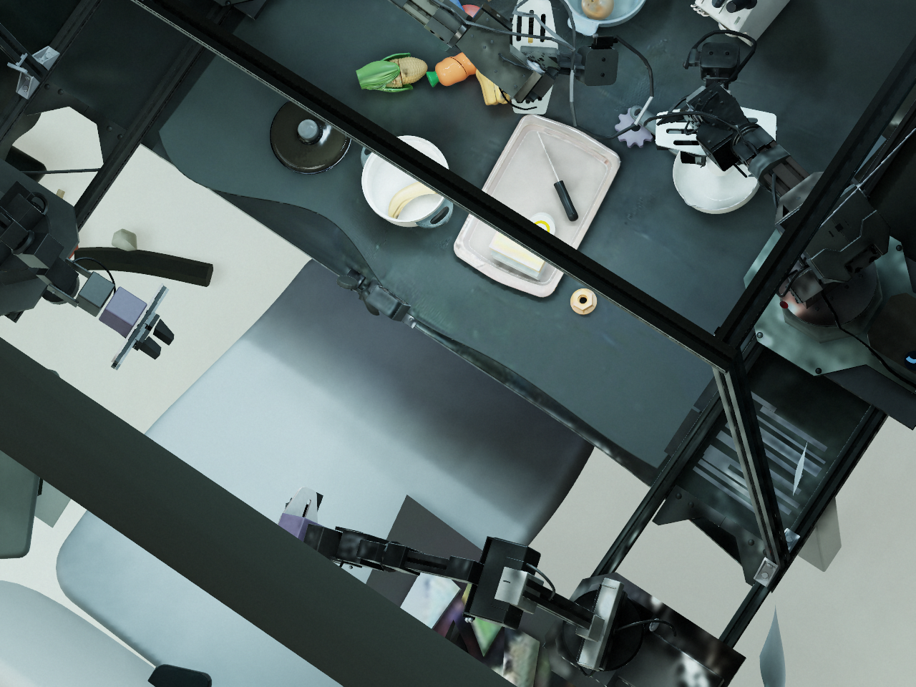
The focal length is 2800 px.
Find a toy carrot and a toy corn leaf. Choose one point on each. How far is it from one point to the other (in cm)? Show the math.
Toy carrot: pixel (449, 71), depth ≈ 369.0 cm
Toy corn leaf: pixel (376, 70), depth ≈ 369.5 cm
Difference in the image plane ≈ 9.6 cm
Depth difference = 369.5 - 369.0 = 0.5 cm
Straight-line distance = √(difference in the image plane² + depth difference²) = √(9.6² + 0.5²) = 9.6 cm
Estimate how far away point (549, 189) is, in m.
3.668
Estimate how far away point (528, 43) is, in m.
3.555
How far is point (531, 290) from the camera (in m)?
3.635
